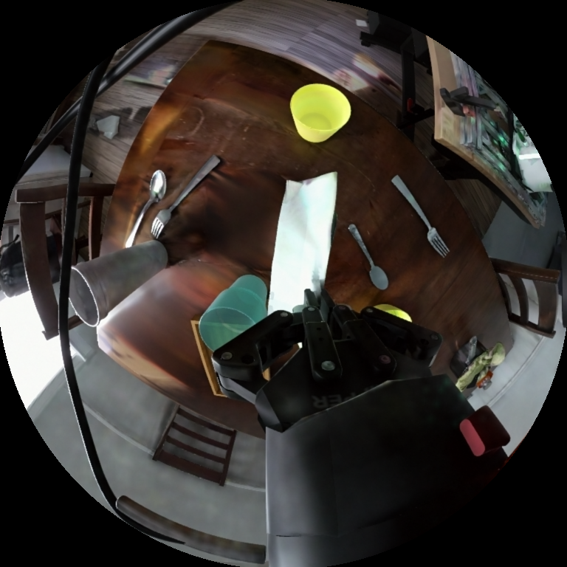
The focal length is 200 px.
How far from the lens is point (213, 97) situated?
0.739 feet

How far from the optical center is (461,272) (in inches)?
12.92

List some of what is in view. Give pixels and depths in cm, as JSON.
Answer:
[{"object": "tall gray cup", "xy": [102, 277], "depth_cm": 18.1}, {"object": "white napkin", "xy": [303, 220], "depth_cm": 17.8}, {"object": "spoon", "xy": [159, 176], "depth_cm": 26.8}, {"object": "utensil", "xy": [211, 162], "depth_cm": 27.5}, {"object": "pot", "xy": [478, 348], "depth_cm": 35.5}, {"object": "chair", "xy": [496, 263], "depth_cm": 31.9}]

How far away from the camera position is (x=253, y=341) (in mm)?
95

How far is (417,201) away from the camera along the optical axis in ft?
0.931

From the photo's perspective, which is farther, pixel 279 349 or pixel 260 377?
pixel 279 349

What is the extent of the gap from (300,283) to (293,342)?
83 millimetres

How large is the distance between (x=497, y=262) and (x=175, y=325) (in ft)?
2.880

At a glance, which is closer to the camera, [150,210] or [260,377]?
[260,377]

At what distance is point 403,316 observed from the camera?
0.349 metres

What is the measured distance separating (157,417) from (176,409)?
17.1 centimetres

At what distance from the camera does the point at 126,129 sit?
0.764m

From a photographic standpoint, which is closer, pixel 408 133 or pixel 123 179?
pixel 123 179

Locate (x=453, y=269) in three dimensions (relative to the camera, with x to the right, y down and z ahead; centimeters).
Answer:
(38.2, -3.2, 32.7)

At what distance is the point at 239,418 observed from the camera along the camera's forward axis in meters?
0.563

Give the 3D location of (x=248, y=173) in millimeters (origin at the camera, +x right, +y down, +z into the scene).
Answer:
(-58, -181, 286)

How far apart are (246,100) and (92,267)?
1.146 ft

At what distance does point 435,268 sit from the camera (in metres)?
0.331
